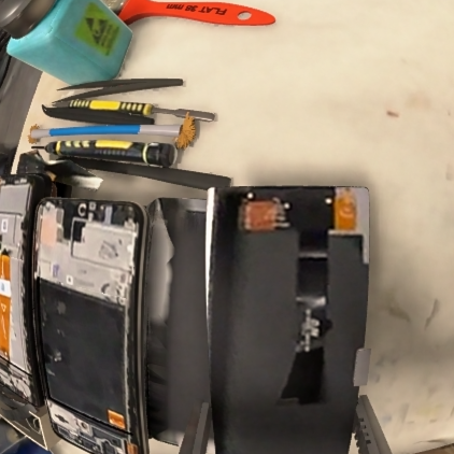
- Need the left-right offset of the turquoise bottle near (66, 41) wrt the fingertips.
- left 12.0 cm
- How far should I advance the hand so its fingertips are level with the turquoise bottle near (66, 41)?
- about 5.0 cm
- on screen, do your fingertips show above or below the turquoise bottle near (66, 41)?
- below
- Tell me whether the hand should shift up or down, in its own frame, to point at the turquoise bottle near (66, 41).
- up
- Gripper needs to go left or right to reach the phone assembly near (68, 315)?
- left
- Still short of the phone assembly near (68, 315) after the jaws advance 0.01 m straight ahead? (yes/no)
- yes
